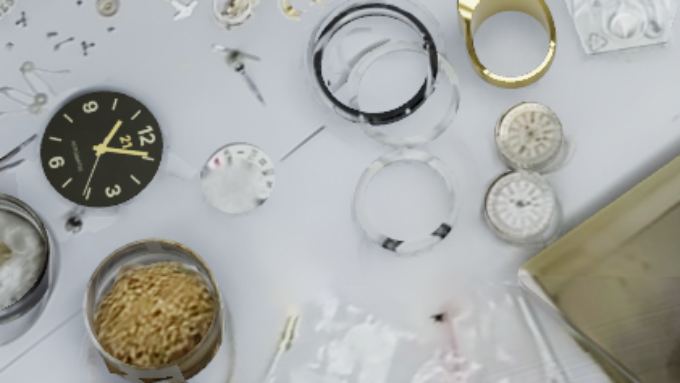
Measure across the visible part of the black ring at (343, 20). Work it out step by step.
True size ≈ 3.3 cm
Edge pixels: (318, 92), (445, 49)
Size in pixels = √((445 − 318)² + (92 − 49)²) = 134 px
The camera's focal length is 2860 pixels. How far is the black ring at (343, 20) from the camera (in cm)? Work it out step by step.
Distance from the camera = focal length × true size ÷ size in pixels = 2860 × 3.3 ÷ 134 = 70.4 cm
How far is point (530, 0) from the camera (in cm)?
70.3
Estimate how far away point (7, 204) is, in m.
0.686
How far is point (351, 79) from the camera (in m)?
0.704
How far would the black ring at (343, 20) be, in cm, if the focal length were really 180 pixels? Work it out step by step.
Distance from the camera = focal length × true size ÷ size in pixels = 180 × 3.3 ÷ 134 = 4.4 cm
